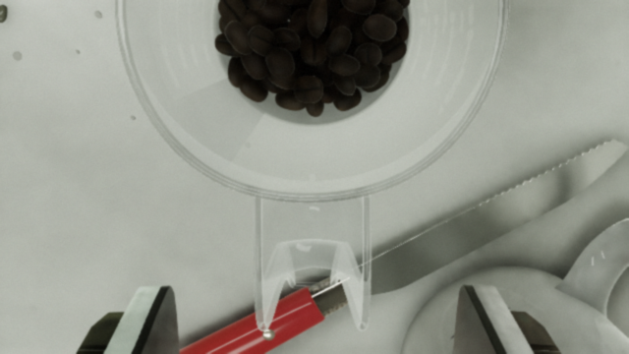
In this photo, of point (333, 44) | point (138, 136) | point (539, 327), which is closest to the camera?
point (539, 327)

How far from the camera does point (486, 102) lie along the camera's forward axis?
21.8 cm

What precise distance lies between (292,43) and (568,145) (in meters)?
0.107

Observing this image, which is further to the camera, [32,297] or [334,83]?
[32,297]

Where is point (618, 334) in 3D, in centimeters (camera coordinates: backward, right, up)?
(-18.6, 9.3, -4.8)

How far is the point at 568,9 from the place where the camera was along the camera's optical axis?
21.1 centimetres

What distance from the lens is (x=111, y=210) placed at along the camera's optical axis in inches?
8.89

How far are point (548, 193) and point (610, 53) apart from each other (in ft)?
0.175

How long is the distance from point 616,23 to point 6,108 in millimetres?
217

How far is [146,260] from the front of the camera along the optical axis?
230mm

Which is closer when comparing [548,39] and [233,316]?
[548,39]

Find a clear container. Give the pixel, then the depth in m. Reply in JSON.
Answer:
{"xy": [298, 225], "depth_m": 0.147}

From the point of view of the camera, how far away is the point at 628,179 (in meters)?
0.224

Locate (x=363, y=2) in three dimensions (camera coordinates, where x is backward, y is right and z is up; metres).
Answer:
(-0.191, 0.015, 0.055)

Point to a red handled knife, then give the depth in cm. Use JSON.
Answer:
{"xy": [528, 197], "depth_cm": 22.2}

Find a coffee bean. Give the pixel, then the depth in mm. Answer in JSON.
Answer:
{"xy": [309, 88], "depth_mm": 199}

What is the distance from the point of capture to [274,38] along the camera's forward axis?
0.651 feet

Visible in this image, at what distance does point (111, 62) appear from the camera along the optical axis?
21.4cm

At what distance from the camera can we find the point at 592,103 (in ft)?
0.715
